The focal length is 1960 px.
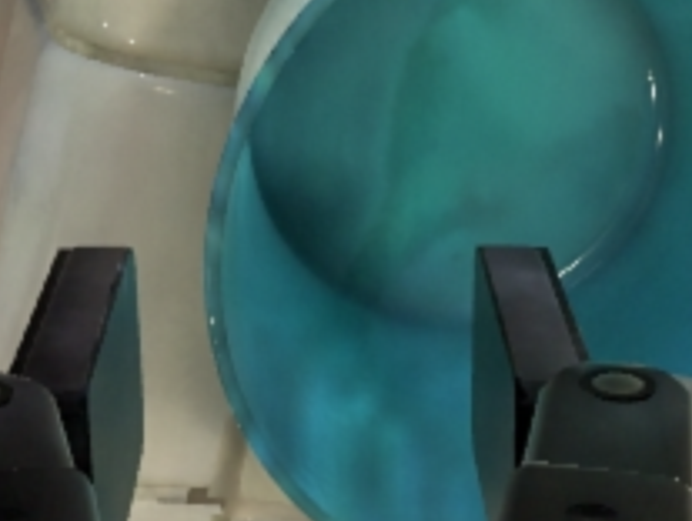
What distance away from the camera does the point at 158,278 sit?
29.5cm

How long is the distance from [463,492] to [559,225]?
5.6 centimetres

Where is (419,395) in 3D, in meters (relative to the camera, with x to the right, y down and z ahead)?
(0.011, 0.019, 0.284)

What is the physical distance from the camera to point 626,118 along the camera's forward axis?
11.90 inches

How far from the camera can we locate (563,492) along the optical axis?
0.400 feet

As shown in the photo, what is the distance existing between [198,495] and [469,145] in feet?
0.232

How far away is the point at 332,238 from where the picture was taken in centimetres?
29.7

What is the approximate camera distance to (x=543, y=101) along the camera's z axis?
0.298m

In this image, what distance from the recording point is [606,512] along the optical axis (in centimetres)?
11.9

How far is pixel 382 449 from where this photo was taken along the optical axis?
0.266m

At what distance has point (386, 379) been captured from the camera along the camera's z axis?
11.15 inches

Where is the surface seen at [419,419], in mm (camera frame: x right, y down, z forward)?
(10, 22, 278)

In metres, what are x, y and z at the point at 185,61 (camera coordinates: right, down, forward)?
(-0.023, -0.029, 0.285)

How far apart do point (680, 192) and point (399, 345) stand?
1.93 inches

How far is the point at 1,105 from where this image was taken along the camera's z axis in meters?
0.328
